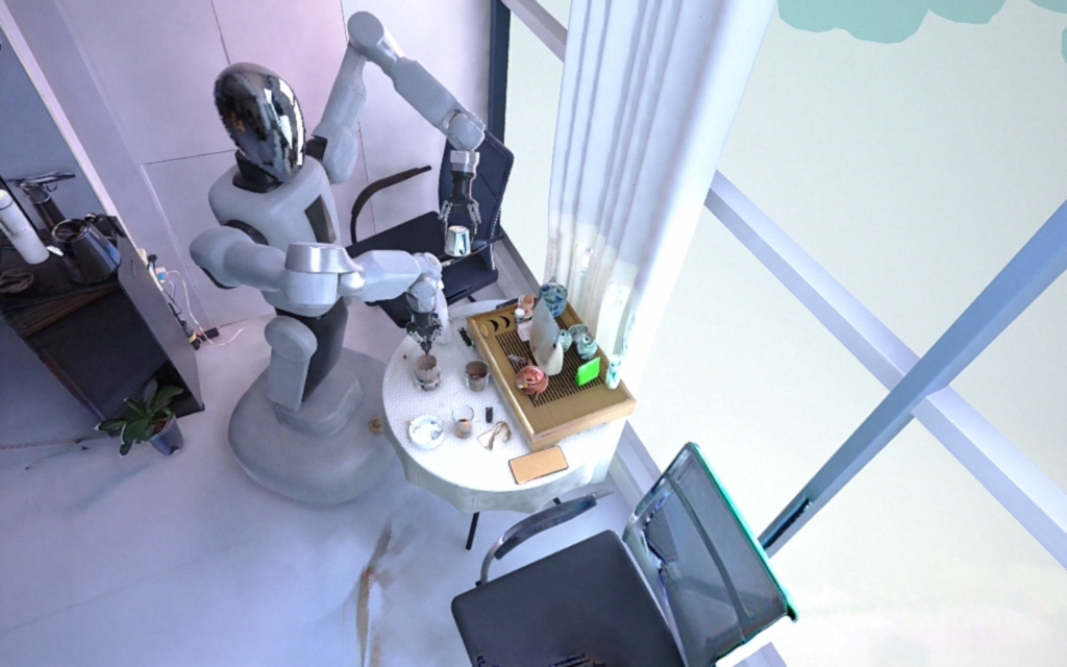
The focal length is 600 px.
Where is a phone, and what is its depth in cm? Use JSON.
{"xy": [525, 464], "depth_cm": 159.8}
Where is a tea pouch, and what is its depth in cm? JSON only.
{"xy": [547, 354], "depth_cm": 166.4}
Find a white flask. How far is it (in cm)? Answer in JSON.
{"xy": [8, 220], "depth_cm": 170.8}
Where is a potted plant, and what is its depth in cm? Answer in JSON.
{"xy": [153, 421], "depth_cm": 215.8}
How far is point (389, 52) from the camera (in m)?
1.560
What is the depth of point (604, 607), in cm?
160.9
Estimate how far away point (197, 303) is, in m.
2.513
